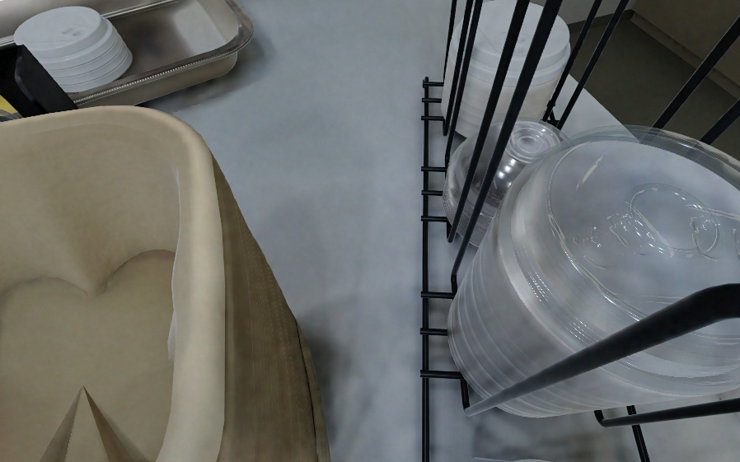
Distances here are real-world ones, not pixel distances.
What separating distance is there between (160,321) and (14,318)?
0.04 metres

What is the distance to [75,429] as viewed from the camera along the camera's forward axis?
9.6cm

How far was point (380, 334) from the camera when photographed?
0.827ft

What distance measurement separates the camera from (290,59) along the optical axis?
422 millimetres

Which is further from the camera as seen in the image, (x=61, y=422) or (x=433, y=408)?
(x=433, y=408)

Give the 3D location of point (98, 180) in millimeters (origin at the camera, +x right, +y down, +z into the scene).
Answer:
(-75, -14, 103)

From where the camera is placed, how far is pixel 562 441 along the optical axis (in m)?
0.21

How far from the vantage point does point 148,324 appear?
0.358 ft

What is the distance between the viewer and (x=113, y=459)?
0.09 meters

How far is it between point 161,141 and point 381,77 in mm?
352

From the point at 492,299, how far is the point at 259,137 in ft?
0.98

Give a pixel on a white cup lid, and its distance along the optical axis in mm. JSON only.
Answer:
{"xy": [48, 44], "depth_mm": 367}

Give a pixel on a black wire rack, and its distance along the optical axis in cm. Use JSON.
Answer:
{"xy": [641, 338], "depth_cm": 5.5}

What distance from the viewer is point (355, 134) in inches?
13.95

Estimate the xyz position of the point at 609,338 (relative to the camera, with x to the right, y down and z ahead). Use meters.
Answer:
(0.045, 0.020, 0.064)

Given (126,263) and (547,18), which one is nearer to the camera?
(547,18)

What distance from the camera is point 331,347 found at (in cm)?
25.0

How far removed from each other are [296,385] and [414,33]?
447mm

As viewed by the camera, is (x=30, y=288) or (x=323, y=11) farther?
(x=323, y=11)
